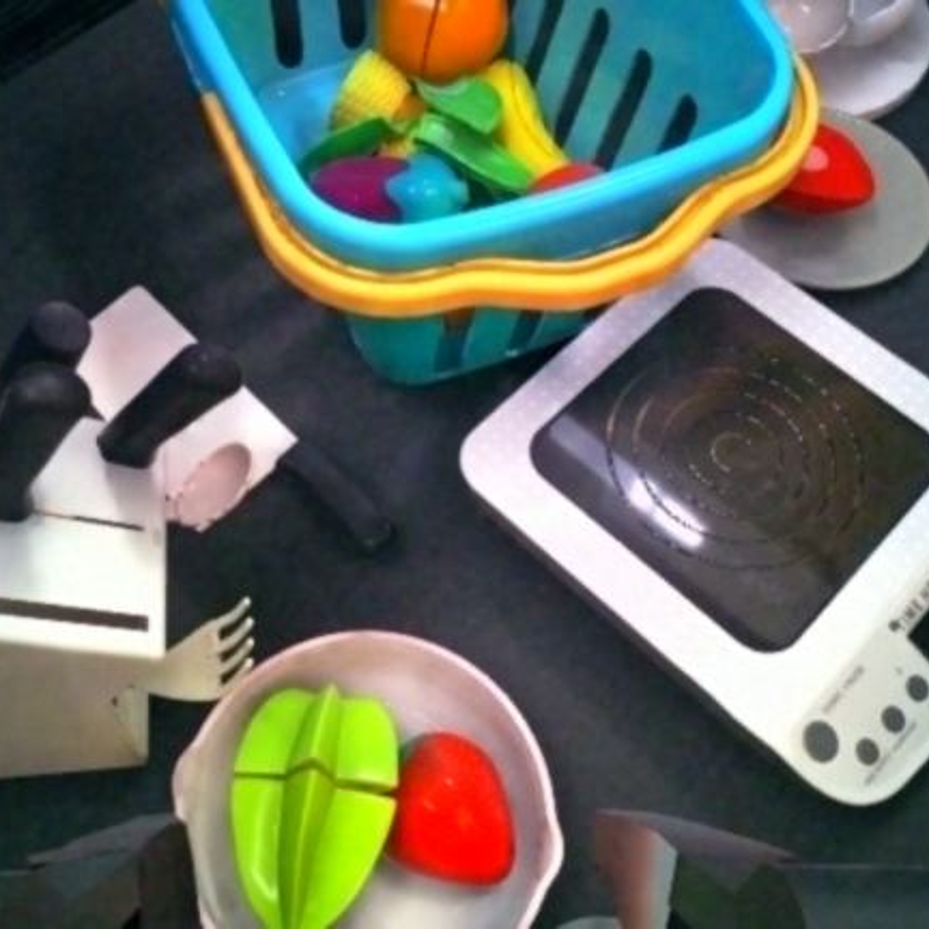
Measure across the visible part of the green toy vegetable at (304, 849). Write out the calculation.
Physical size ≈ 4.5 cm
Edge pixels: (234, 849), (382, 849)
Size in pixels = 382 − 234 = 148 px
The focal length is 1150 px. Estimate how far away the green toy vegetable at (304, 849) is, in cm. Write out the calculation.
Depth = focal length × physical size / size in pixels = 1150 × 4.5 / 148 = 35.0 cm
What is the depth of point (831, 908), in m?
0.118
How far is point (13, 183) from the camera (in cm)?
51.8
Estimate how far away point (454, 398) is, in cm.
46.3
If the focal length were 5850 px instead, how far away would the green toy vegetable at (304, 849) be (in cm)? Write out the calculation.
Depth = focal length × physical size / size in pixels = 5850 × 4.5 / 148 = 177.9 cm
